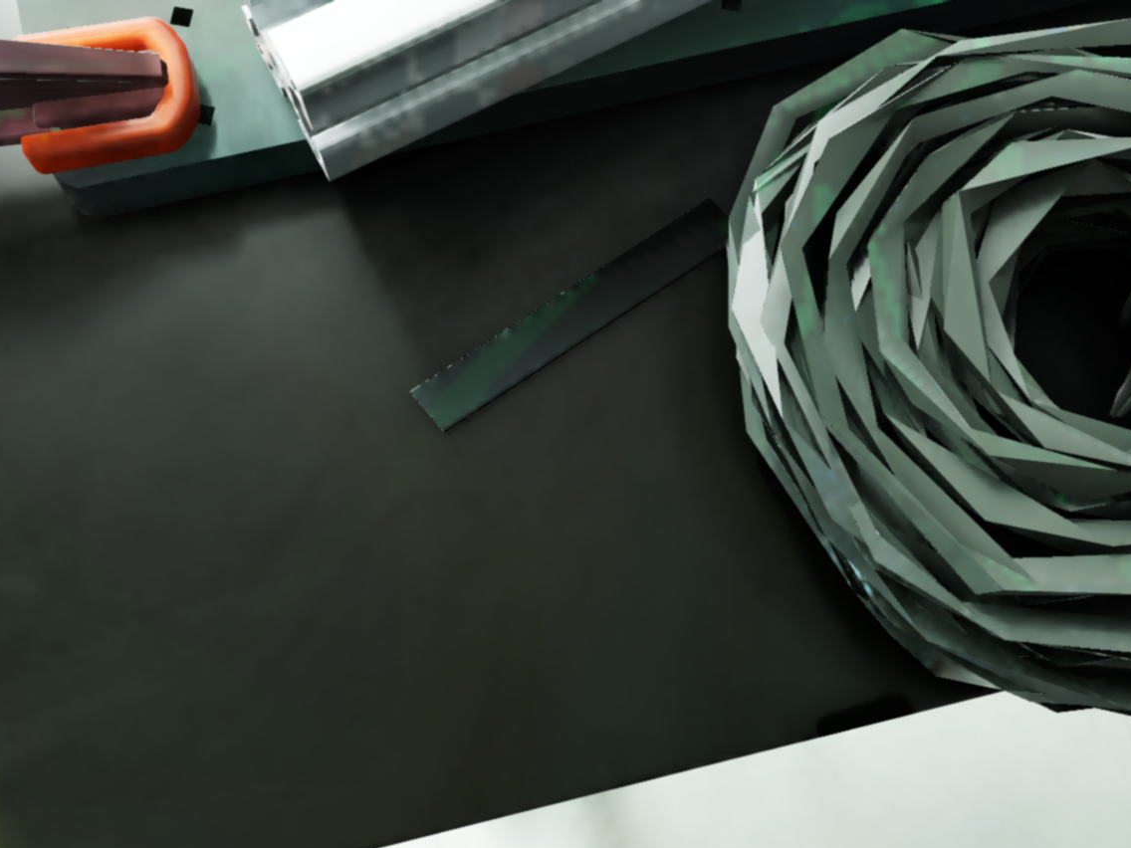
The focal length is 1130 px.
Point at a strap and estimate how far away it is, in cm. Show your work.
Location: (712, 225)
Edges: (562, 293), (590, 337)
Size in pixels = √((590 − 562)² + (337 − 293)²) = 52 px
Actual size ≈ 1.2 cm
Depth = focal length × actual size / size in pixels = 1130 × 1.2 / 52 = 26.1 cm
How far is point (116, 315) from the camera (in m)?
0.264
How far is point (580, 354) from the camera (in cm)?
26.5
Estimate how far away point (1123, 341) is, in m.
0.268
